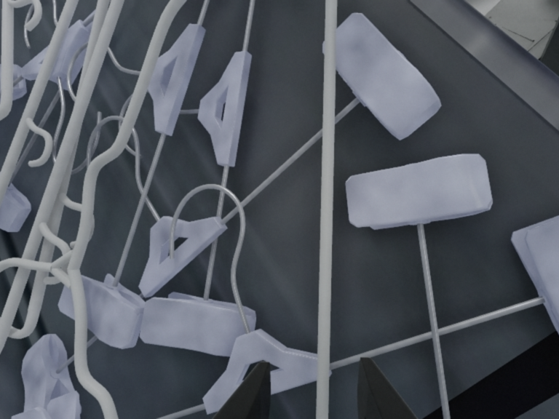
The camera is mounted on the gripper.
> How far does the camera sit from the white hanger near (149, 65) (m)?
around 0.171 metres
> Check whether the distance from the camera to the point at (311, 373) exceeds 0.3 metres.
no
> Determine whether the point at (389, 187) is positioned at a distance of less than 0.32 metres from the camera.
yes
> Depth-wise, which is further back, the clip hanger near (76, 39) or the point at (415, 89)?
the clip hanger near (76, 39)
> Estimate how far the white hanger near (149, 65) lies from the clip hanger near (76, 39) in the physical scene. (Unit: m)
around 0.103 metres
